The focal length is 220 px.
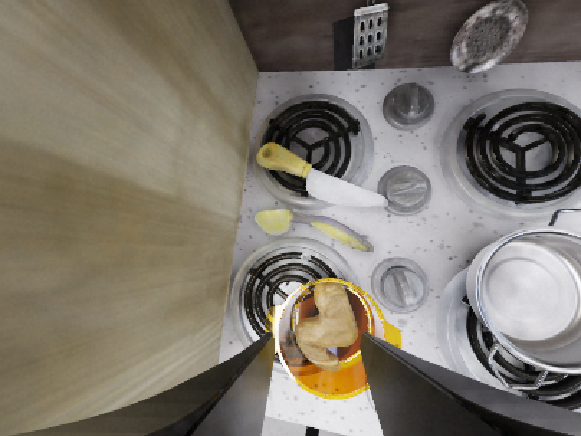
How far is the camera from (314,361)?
0.185 m

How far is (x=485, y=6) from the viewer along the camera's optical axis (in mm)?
165

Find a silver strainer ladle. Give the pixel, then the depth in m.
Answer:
[463,38], 0.186 m

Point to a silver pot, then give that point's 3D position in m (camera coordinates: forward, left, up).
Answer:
(545, 318), at (0.161, -0.208, -0.081)

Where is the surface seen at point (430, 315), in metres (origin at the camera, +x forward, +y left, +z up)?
(0.197, -0.135, -0.093)

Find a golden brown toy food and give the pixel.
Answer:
[328, 321]

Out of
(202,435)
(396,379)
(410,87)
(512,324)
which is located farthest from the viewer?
(410,87)

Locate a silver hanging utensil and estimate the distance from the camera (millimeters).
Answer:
[373, 13], 183 millimeters

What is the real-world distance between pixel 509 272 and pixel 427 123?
0.162 metres

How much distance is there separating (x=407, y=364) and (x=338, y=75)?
0.955ft

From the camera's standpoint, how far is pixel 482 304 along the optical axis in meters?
0.150

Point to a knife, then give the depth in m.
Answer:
(279, 156), 0.222 m

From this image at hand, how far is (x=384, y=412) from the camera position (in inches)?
2.88

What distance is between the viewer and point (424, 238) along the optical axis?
209 millimetres

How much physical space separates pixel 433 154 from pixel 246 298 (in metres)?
0.242

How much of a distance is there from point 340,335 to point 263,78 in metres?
0.300

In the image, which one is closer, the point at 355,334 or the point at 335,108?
the point at 355,334

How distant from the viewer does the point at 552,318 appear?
160 millimetres

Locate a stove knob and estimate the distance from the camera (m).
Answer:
(403, 196), 0.209 m

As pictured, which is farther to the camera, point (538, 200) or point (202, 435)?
point (538, 200)

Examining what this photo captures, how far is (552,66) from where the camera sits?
0.680 feet

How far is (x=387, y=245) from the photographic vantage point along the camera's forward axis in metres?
0.216

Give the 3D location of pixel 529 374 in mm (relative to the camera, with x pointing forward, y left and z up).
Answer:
(159, -192, -125)
